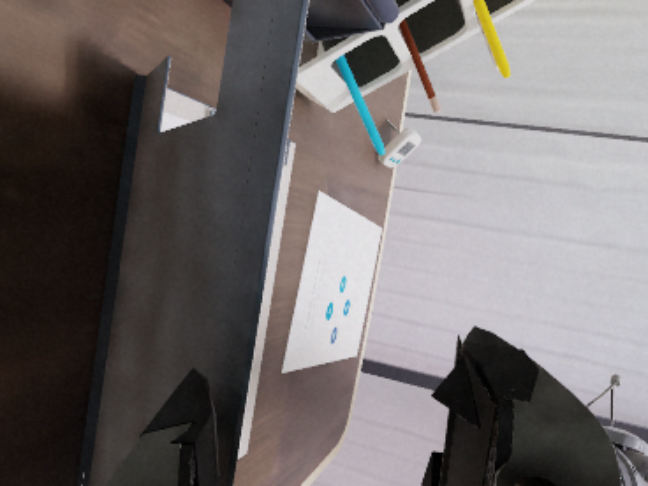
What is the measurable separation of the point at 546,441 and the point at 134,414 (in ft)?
0.644

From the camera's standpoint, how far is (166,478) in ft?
0.343

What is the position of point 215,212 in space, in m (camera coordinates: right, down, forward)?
(-0.033, -0.009, 0.170)

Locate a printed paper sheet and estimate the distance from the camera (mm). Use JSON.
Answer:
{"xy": [328, 307], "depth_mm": 739}

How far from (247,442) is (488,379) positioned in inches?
20.32

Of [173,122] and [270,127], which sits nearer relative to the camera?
[270,127]

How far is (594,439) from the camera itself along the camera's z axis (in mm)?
95

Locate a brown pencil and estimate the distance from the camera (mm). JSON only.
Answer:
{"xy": [416, 60], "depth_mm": 519}

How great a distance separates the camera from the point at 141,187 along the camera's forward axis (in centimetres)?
30.4

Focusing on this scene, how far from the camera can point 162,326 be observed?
216 millimetres

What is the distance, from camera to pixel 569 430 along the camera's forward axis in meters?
0.096

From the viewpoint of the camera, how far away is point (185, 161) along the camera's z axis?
21.5cm

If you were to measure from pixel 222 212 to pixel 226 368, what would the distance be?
0.046 meters

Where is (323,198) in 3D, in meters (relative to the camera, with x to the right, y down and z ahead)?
(-0.001, -0.052, 0.657)

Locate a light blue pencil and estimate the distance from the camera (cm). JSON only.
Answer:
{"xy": [346, 69], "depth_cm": 52.5}

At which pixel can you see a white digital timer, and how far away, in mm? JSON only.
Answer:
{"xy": [405, 136], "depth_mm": 802}

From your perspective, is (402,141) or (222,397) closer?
(222,397)

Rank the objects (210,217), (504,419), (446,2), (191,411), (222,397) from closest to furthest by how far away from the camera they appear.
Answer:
1. (504,419)
2. (191,411)
3. (222,397)
4. (210,217)
5. (446,2)

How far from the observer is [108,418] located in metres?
0.312

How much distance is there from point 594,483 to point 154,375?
0.168 meters

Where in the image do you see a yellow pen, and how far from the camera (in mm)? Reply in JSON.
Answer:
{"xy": [493, 44], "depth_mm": 473}

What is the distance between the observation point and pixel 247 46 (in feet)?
0.530
